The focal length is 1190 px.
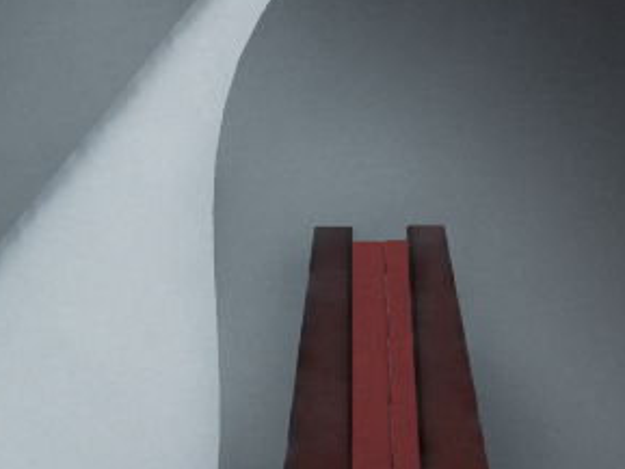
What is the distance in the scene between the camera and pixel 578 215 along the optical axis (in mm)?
146

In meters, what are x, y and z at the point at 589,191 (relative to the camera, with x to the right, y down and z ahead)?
(0.034, -0.005, 0.146)

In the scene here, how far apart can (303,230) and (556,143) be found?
0.033 meters

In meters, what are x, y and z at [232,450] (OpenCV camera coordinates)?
(-0.010, 0.026, 0.143)

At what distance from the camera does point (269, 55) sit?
0.149 meters

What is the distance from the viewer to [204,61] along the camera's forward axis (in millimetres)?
152

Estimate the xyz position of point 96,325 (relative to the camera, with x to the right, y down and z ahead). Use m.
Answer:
(-0.027, 0.011, 0.149)

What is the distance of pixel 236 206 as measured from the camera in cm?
14.7

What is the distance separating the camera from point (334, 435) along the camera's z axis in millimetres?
89

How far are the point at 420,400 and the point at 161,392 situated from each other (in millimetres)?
62

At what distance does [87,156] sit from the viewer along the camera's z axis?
0.496 feet

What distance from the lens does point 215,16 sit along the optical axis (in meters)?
0.153

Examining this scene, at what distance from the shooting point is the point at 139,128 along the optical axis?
0.497 feet

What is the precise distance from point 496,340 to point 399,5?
4.4 centimetres

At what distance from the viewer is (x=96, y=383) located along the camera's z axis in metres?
0.148

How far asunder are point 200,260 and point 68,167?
2.1 centimetres
